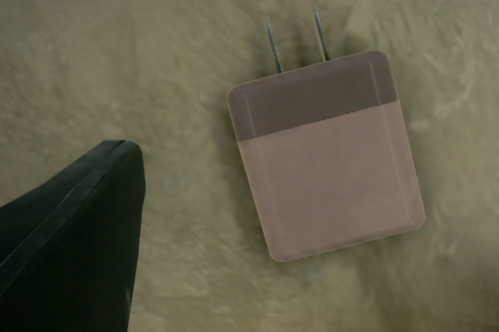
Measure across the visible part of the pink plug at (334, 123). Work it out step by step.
True span ≈ 4.1 cm
Edge pixels: (239, 147), (400, 107)
Span in pixels = √((400 - 239)² + (147 - 107)²) = 166 px
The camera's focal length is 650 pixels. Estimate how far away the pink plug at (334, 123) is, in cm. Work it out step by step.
Depth = focal length · true span / span in pixels = 650 · 4.1 / 166 = 16.1 cm
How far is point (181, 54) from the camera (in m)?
0.184
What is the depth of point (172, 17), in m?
0.184
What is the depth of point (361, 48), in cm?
18.2
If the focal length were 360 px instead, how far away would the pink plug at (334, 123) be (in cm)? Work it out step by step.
Depth = focal length · true span / span in pixels = 360 · 4.1 / 166 = 8.9 cm
